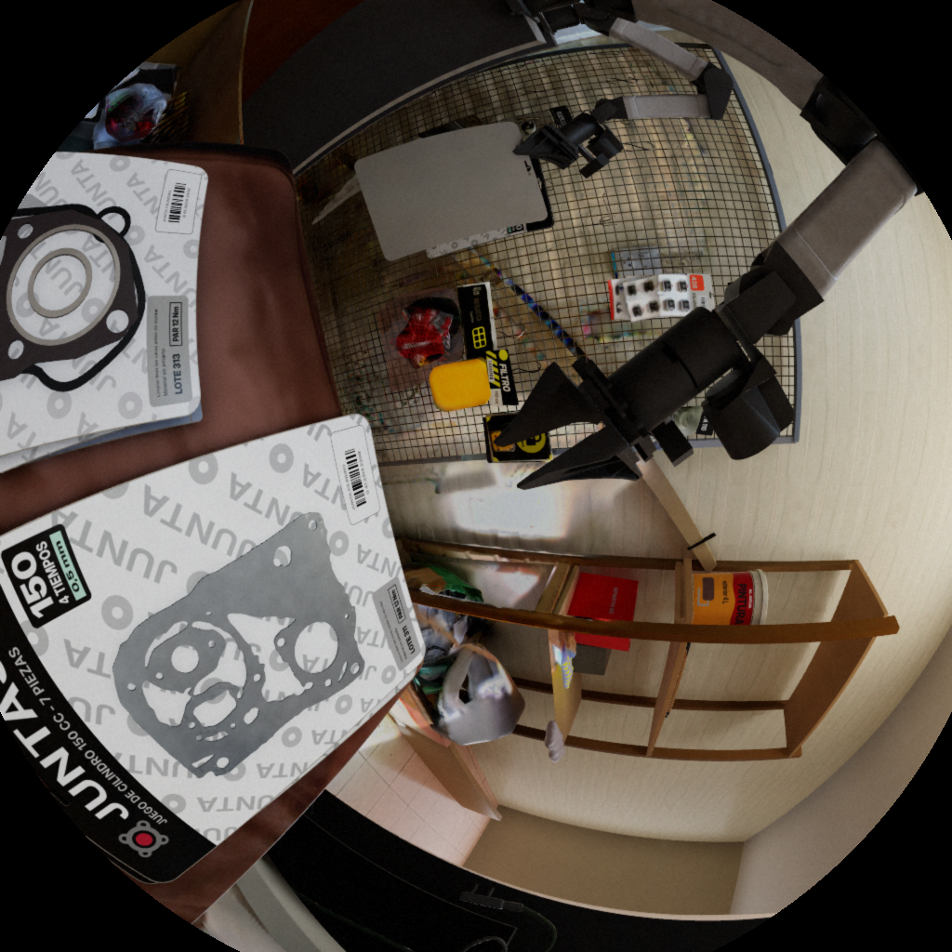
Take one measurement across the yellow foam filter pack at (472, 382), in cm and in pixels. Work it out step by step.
Physical size ≈ 12.6 cm
Opposite edges: (470, 358), (475, 406)
Apparent size = √((475 − 470)² + (406 − 358)²) = 48 px
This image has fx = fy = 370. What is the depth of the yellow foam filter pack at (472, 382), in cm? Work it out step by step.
Distance = focal length × physical size ÷ apparent size = 370 × 12.6 ÷ 48 = 97.1 cm
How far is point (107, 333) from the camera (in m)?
0.101
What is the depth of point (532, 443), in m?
0.938
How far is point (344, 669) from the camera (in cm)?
25.1
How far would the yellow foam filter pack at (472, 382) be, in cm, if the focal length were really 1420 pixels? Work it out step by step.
Distance = focal length × physical size ÷ apparent size = 1420 × 12.6 ÷ 48 = 372.8 cm
